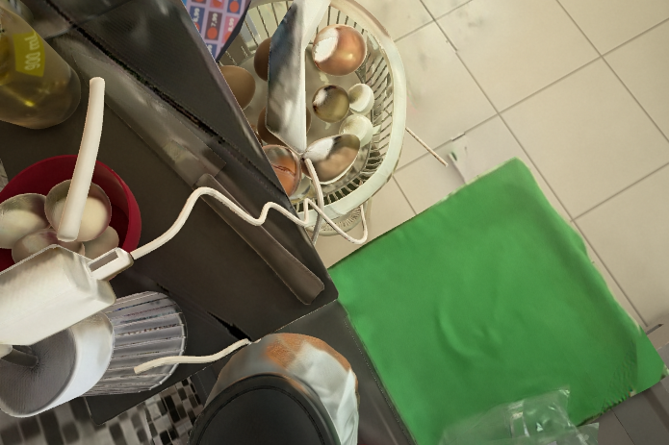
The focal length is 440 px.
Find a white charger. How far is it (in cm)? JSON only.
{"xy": [71, 284], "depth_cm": 21.7}
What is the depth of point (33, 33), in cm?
39.2
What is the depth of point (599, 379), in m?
0.614
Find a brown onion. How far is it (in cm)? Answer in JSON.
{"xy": [337, 40], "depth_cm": 56.9}
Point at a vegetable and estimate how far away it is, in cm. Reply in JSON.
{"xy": [324, 153], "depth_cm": 52.6}
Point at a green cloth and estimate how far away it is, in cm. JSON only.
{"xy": [477, 365], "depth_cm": 62.3}
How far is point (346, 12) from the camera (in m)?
0.612
